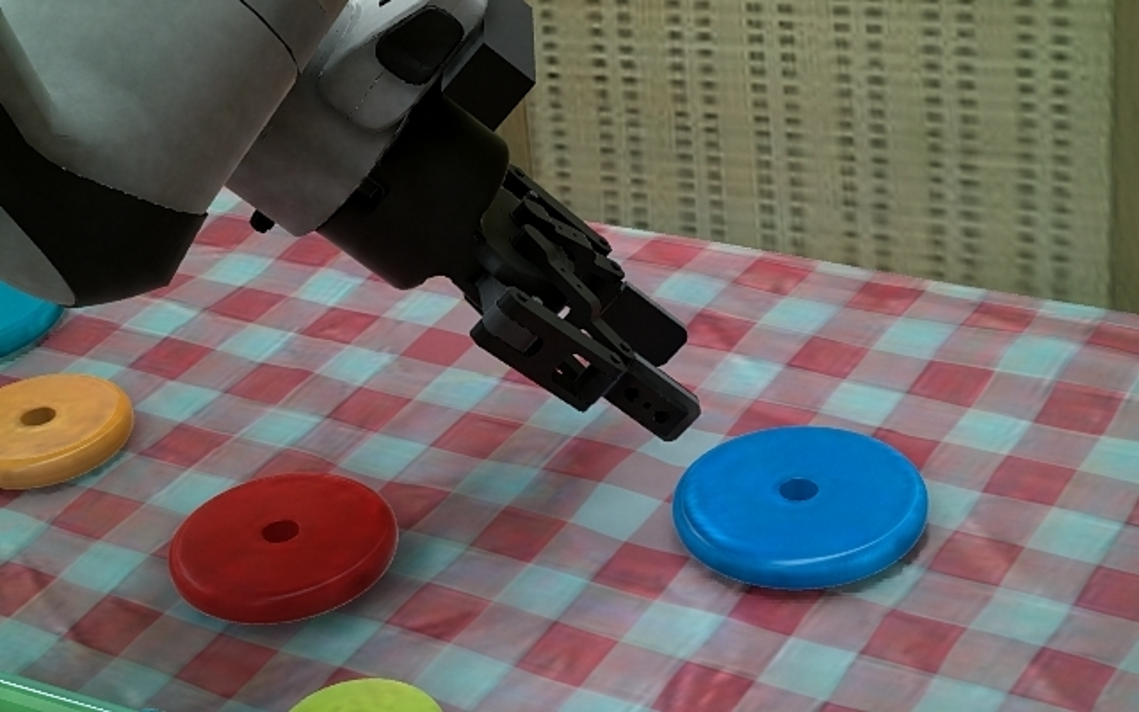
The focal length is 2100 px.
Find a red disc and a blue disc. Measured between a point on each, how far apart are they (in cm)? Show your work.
Red disc: at (271, 533), depth: about 90.7 cm
Blue disc: at (787, 492), depth: about 90.0 cm
Offset in the image plane: about 22.3 cm
Depth offset = 90.7 - 90.0 = 0.7 cm
Distance = sqrt(offset in the image plane^2 + depth offset^2) = sqrt(22.3^2 + 0.7^2) = 22.3 cm
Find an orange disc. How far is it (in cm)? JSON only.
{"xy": [36, 420], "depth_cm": 101.1}
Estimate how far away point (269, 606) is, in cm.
85.9
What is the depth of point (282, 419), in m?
1.011
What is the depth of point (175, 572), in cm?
88.3
